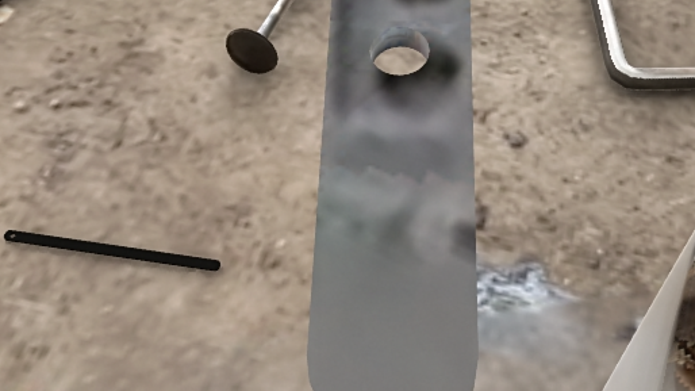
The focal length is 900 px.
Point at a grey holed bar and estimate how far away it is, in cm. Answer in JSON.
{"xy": [371, 299], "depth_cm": 13.0}
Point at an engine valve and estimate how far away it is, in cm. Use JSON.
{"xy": [240, 49], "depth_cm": 58.0}
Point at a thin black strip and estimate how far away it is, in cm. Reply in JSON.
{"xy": [92, 248], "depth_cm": 50.3}
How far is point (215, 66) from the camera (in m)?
0.59
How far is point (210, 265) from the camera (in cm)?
50.2
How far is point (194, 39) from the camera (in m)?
0.61
